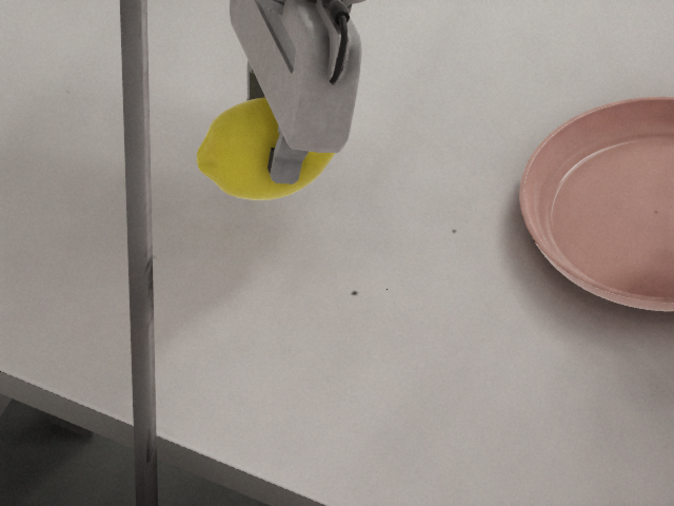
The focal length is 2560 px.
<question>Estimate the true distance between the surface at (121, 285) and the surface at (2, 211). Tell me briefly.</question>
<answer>The estimated distance from the surface at (2, 211) to the surface at (121, 285) is 0.10 metres.</answer>
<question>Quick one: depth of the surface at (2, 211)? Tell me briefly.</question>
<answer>The distance from the camera to the surface at (2, 211) is 1.71 metres.</answer>
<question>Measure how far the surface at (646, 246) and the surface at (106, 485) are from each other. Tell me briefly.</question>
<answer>From the surface at (646, 246) to the surface at (106, 485) it is 0.94 metres.</answer>
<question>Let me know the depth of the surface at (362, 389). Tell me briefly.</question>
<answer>The surface at (362, 389) has a depth from the camera of 1.62 metres.</answer>
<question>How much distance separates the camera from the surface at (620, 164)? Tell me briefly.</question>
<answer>From where the picture was taken, the surface at (620, 164) is about 1.75 metres away.</answer>
